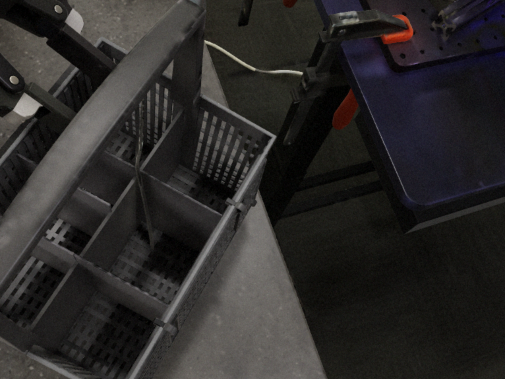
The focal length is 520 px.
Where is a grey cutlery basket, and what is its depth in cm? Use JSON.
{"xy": [57, 183], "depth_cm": 24.5}
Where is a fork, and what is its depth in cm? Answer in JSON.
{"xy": [138, 156], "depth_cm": 33.7}
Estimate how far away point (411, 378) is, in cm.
149.6
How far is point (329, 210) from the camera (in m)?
1.59
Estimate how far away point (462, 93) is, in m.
0.59
